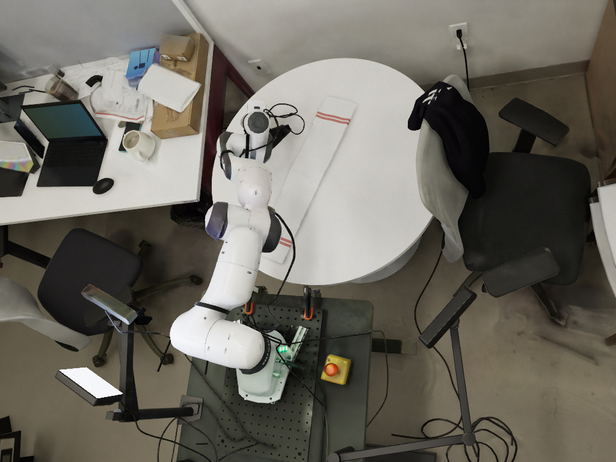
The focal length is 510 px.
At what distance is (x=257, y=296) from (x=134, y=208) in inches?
30.08

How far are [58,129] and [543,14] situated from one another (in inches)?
83.79

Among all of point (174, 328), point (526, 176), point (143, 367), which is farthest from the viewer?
point (143, 367)

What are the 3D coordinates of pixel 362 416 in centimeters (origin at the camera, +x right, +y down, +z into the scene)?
(16.0, 54.5, 151.3)

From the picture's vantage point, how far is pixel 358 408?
59.98 inches

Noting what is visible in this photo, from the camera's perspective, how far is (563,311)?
214.3 centimetres

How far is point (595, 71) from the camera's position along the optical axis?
2.283 meters

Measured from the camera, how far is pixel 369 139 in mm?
1889

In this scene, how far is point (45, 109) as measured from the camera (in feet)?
7.214

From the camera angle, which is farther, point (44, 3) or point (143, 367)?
point (143, 367)

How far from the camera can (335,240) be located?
5.947 ft

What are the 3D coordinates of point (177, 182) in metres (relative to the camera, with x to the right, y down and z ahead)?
(-0.533, -0.197, 2.098)

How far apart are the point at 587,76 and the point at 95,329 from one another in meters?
2.547

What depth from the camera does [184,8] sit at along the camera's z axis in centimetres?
206.3

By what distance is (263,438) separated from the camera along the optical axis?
5.152 feet

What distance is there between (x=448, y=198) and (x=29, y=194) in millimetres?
1838

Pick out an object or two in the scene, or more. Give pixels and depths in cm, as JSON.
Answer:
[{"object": "white towel", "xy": [335, 113], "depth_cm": 195.5}, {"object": "large brown cardboard box", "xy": [186, 124], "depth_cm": 207.0}, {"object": "desk chair", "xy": [68, 278], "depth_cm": 243.1}, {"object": "office chair", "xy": [521, 191], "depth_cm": 193.9}, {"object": "black laptop", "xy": [69, 160], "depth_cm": 229.8}]

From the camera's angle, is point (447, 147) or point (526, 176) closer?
point (447, 147)
